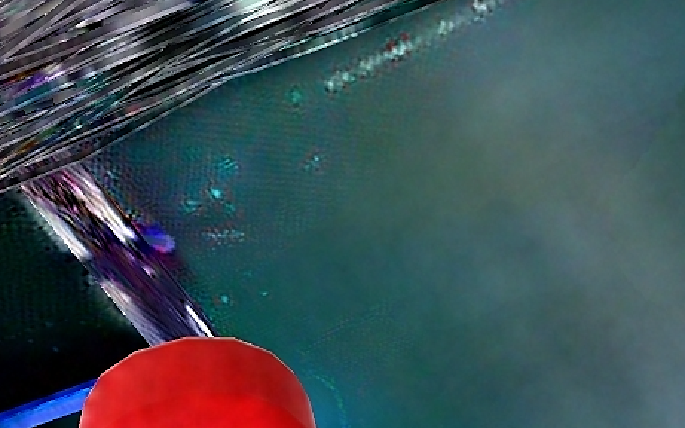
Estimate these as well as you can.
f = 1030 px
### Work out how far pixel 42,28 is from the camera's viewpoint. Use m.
Approx. 0.46 m.

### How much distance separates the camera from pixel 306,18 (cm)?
Approx. 50 cm.

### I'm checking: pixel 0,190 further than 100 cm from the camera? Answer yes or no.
No.

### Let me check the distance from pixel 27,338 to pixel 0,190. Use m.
Approx. 0.13 m.

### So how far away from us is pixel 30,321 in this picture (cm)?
Approx. 65 cm.

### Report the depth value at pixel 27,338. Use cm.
Approx. 66 cm.

